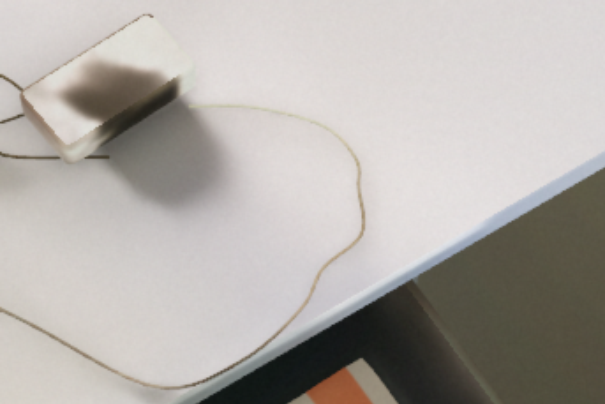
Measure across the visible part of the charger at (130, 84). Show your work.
Real size: about 13.3 cm
Endpoints: (33, 125), (192, 58)
Size in pixels = sqrt((192 - 33)^2 + (125 - 58)^2) = 173 px
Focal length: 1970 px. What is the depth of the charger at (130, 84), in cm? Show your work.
Distance = focal length * real size / size in pixels = 1970 * 13.3 / 173 = 151.5 cm
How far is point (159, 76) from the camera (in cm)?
152.2
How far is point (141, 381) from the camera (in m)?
1.46
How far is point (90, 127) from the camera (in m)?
1.50
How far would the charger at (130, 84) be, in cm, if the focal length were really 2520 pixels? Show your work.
Distance = focal length * real size / size in pixels = 2520 * 13.3 / 173 = 193.7 cm
